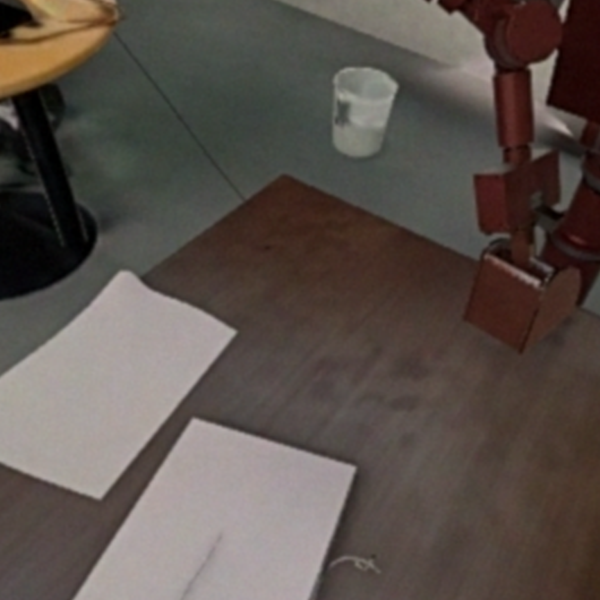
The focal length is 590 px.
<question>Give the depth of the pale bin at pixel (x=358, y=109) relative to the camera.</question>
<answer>2463 mm</answer>
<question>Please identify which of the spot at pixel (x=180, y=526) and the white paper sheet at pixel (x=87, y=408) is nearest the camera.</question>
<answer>The spot at pixel (x=180, y=526)</answer>
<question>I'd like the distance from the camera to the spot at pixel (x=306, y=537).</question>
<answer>628 mm</answer>
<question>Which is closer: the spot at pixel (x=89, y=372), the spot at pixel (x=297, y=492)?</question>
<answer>The spot at pixel (x=297, y=492)</answer>
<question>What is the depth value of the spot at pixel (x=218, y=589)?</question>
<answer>586 mm</answer>
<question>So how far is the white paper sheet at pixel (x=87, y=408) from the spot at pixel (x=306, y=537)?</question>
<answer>332 mm</answer>
